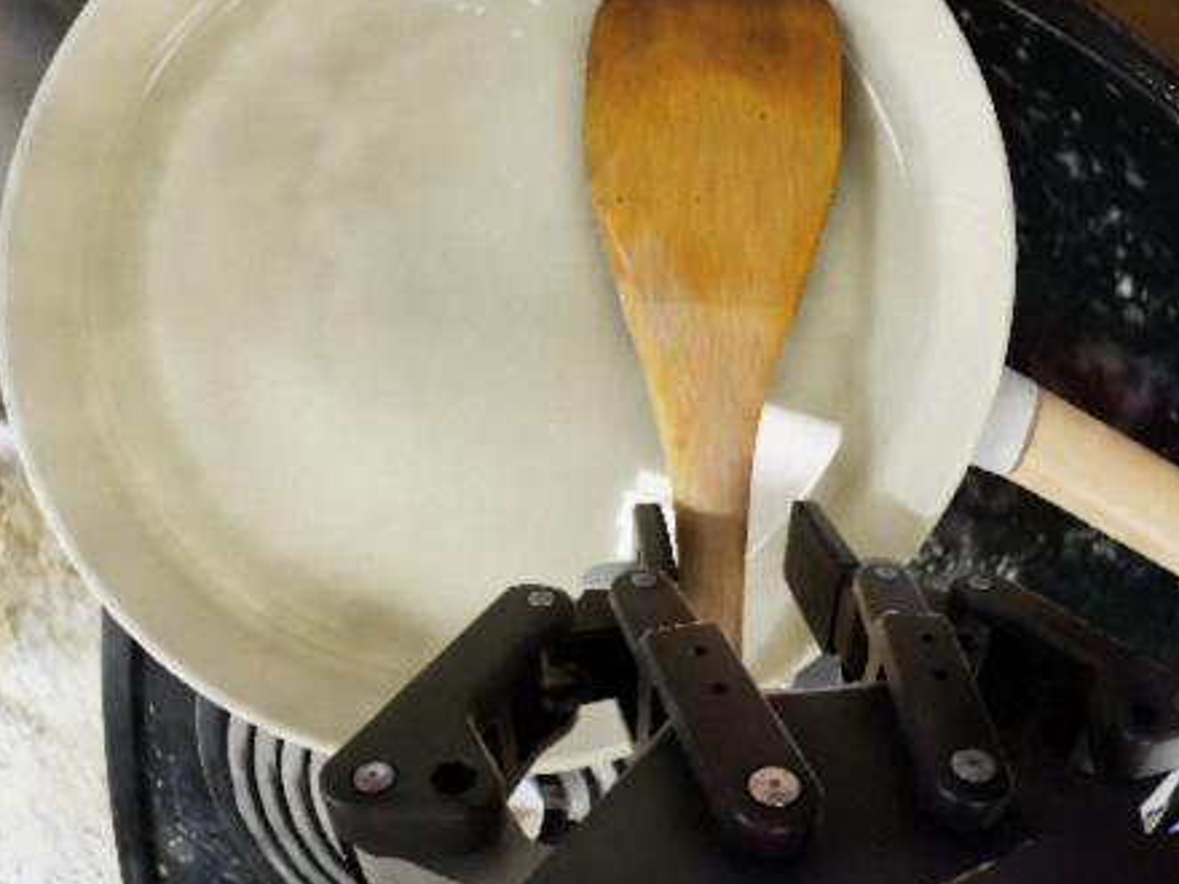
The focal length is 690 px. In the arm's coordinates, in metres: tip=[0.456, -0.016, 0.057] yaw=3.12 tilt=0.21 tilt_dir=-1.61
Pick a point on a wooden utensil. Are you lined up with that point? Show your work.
Wooden utensil: pixel (711, 258)
Going straight down, the gripper lands at: (720, 534)
Gap right in the picture: about -0.001 m
Gap up in the picture: about 0.072 m
Picture right, in the arm's axes = (cos(yaw), sin(yaw)) = (cos(3.12), sin(3.12)) = (-1.000, 0.022)
Picture up, in the arm's axes = (-sin(yaw), cos(yaw)) = (-0.022, -1.000)
Move = gap right * picture right + gap up * picture up = -0.001 * (-1.000, 0.022) + 0.072 * (-0.022, -1.000) = (-0.001, -0.072) m
Goal = tip + move = (0.456, -0.016) + (-0.001, -0.072) = (0.455, -0.088) m
Distance to move = sqrt((-0.001)^2 + (-0.072)^2) = 0.072 m
Lined up (within 0.02 m)? 0.072 >= 0.02, so no
